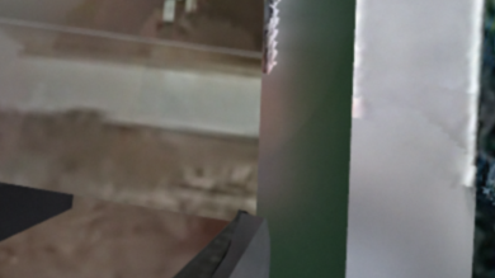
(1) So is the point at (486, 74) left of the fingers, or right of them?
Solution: It's right for the point at (486, 74).
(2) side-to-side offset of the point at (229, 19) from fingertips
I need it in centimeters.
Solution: 6.8 centimetres to the left, roughly.
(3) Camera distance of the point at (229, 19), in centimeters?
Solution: 33.7 centimetres, roughly.
